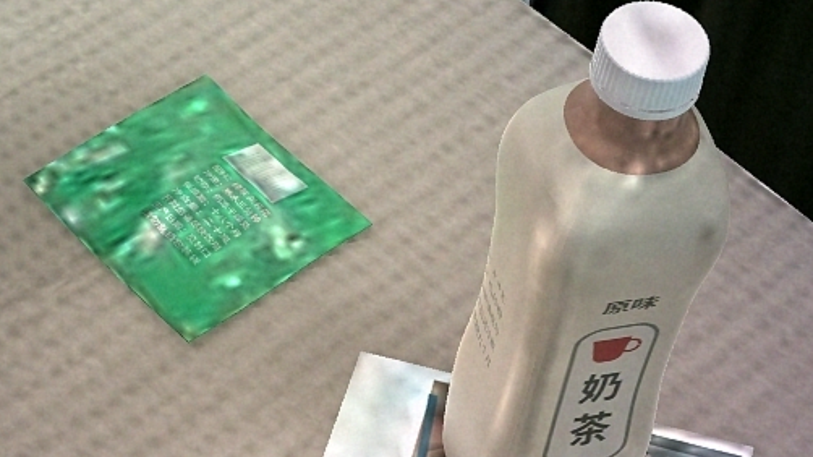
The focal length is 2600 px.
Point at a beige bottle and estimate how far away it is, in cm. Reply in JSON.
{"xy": [572, 383], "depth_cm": 78.9}
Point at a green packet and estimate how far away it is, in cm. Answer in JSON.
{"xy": [204, 205], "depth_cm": 94.4}
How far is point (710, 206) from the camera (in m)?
0.736
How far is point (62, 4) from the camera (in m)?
1.022
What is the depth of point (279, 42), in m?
1.016
